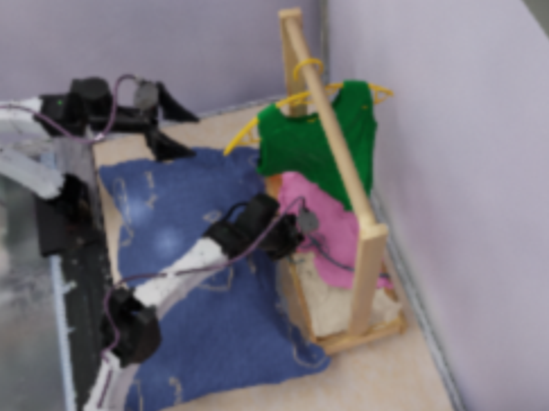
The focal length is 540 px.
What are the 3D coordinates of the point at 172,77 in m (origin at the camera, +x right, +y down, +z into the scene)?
(-0.280, -0.373, 1.696)

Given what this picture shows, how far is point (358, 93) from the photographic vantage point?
3.793 feet

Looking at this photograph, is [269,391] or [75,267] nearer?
[269,391]

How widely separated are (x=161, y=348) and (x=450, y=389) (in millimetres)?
689

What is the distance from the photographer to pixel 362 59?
4.486 feet

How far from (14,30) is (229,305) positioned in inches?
33.19

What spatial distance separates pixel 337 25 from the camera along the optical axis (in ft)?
5.00

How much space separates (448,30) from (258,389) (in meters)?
0.92

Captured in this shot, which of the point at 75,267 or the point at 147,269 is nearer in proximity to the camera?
the point at 147,269

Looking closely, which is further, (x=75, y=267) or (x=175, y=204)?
(x=75, y=267)

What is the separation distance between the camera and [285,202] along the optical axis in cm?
153.3

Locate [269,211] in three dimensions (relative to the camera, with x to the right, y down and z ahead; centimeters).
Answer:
(-0.1, 1.3, 116.3)

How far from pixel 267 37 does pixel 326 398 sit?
103.1cm

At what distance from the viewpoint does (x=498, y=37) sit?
69.1cm

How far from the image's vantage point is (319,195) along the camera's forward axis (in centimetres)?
148.4

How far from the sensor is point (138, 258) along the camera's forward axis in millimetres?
1399

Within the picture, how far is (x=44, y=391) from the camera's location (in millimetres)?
1386
